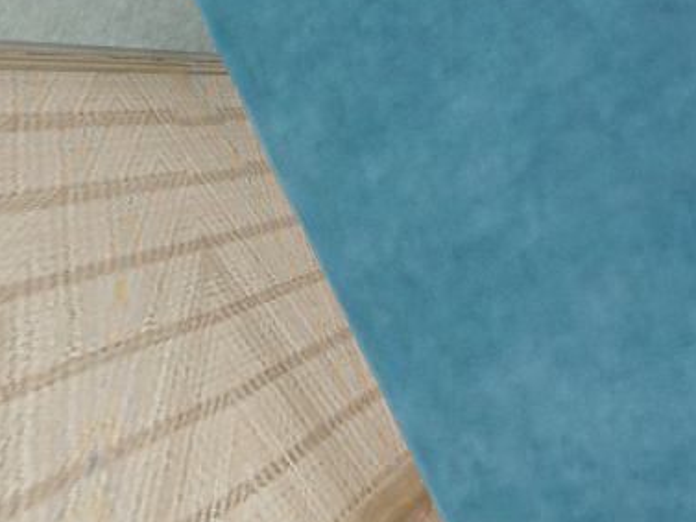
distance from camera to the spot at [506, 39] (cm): 48.6
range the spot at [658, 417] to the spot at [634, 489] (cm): 4.8
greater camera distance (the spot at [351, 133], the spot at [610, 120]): spot at [351, 133]
